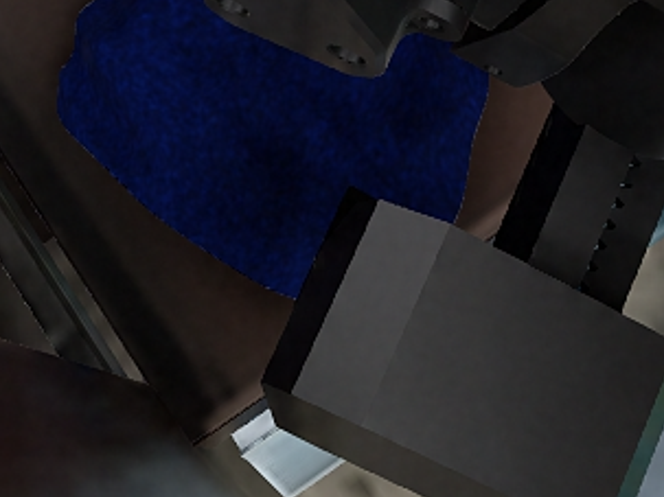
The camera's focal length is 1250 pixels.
The distance between the lens and the spot at pixel (610,259) is 21 cm.
The distance between the lens and the spot at pixel (378,441) is 19 cm.
The distance between the lens and the spot at pixel (342,375) is 19 cm.
The distance between the lens and the spot at pixel (529,68) is 19 cm.
The distance between the lens and the spot at pixel (202,230) is 33 cm.
